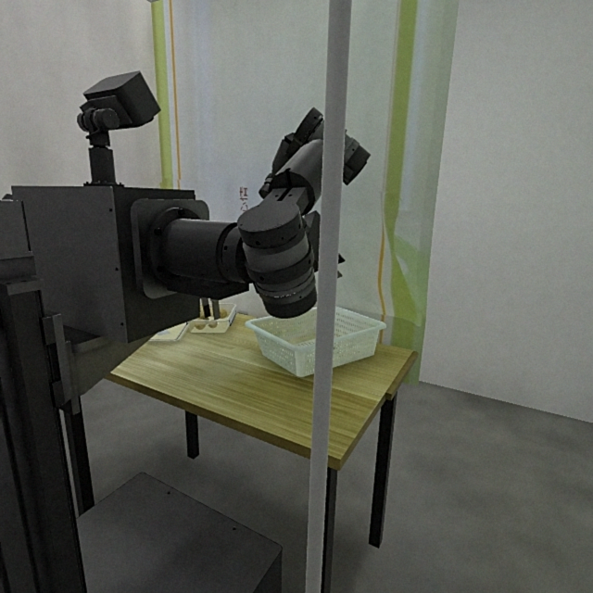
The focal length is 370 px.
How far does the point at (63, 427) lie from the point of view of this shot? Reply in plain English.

Depth: 1.97 m.

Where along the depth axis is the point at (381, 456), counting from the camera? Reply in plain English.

The depth is 1.25 m.

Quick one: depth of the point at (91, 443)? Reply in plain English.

1.85 m from the camera.

